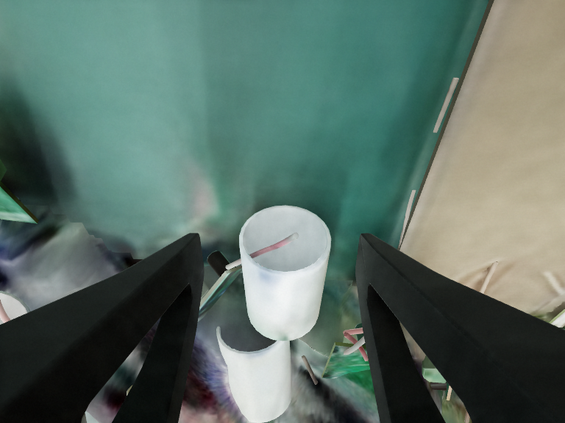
Which way must you shift to be aligned with pixel (32, 258): left or right?
left
What's the remaining forward stroke to pixel (32, 258), in millimetres? Digits only.
10
Which way, and how far, should the hand shift sideways to be centered on pixel (463, 76), in millimetres? Digits only. Positive means right.
43
Pixel (552, 142) relative to the end effector axis, up/down, as seen from the wrist camera, in millimetres? Digits only. Use signs: + is up.
29
In the approach direction, what's the distance between the fingertips and pixel (463, 76), in millimetres? Digits only.
6
